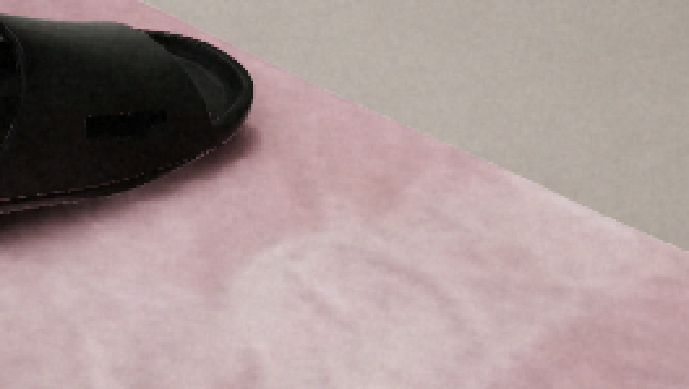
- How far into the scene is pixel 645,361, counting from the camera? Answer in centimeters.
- Roughly 67.1 cm
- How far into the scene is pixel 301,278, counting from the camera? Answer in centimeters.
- Roughly 67.8 cm
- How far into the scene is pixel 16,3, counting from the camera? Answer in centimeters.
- Roughly 83.3 cm
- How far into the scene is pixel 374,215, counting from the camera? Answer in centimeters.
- Roughly 72.5 cm
